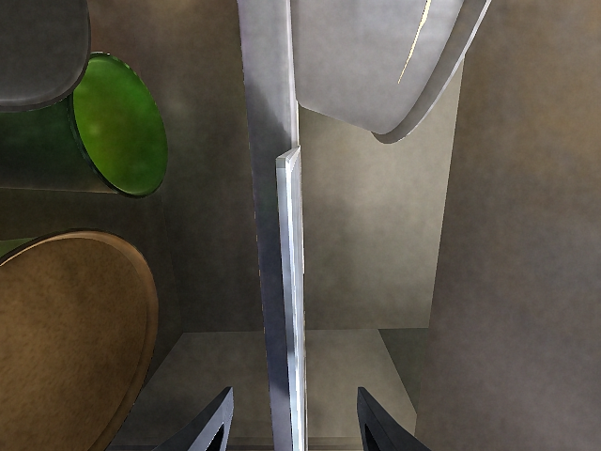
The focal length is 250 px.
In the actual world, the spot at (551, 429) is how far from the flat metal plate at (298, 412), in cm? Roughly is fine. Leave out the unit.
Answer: 56
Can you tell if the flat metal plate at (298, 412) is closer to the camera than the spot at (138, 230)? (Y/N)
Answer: Y
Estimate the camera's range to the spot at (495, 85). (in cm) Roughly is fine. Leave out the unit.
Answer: 50
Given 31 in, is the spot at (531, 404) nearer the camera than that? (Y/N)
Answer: Y
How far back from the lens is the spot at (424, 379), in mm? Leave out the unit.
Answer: 833
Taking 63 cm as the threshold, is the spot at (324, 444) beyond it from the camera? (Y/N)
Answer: Y
